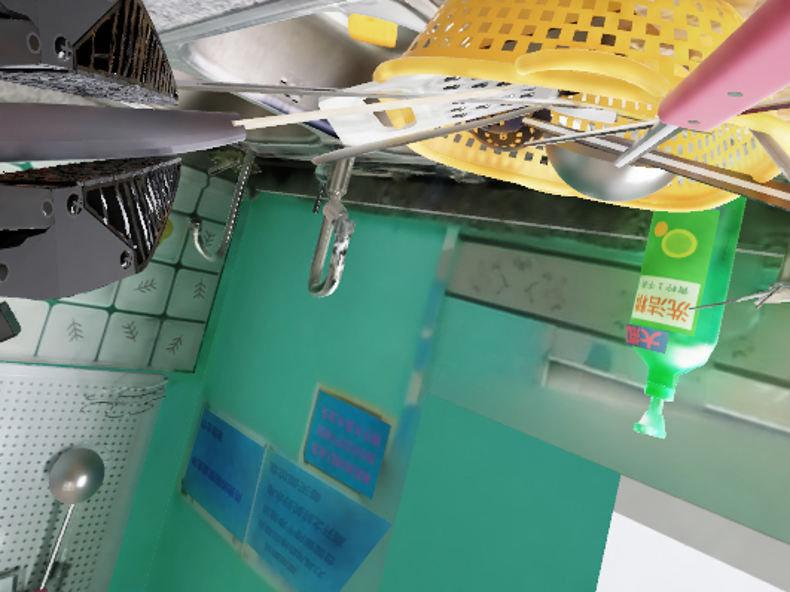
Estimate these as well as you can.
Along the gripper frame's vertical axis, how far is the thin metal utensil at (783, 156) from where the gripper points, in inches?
0.4 down
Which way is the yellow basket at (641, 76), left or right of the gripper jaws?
right
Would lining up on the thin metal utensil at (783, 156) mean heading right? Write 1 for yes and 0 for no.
1
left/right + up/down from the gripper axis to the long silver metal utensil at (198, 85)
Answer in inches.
0.9 left and 0.9 up
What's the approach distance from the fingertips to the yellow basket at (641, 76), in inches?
2.6
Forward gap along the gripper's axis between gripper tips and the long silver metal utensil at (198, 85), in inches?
3.3
